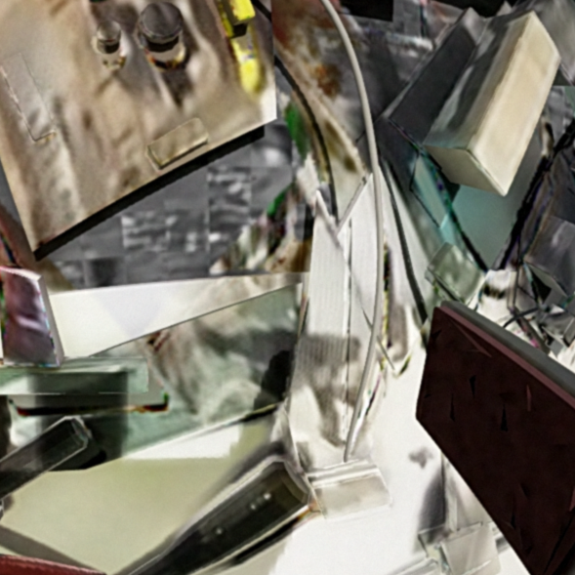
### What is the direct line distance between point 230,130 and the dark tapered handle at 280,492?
I'd say 11.8 centimetres.

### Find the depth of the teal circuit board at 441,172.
Its depth is about 15.0 centimetres.

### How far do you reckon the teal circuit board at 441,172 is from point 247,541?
It comes to 14.5 centimetres.

